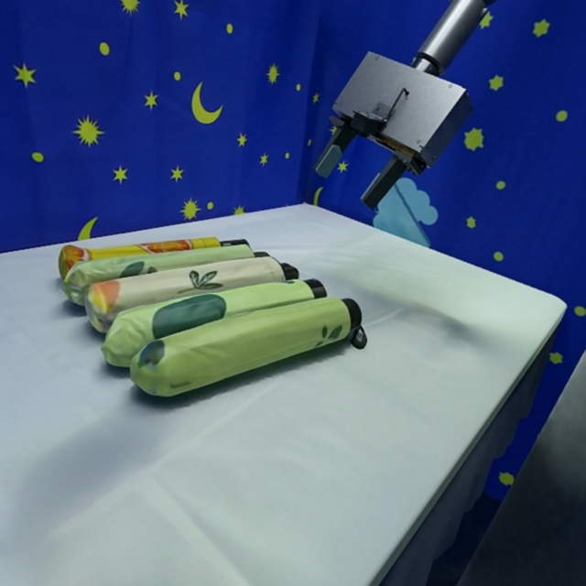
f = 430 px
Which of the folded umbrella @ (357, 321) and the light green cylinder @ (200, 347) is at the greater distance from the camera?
folded umbrella
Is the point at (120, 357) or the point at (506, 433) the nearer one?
point at (120, 357)
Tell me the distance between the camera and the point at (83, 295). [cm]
47.2
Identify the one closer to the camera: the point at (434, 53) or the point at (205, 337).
point at (205, 337)
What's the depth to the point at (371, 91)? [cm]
54.5
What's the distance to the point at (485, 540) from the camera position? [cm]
46.2
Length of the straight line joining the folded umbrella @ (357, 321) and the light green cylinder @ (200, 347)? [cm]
20.1
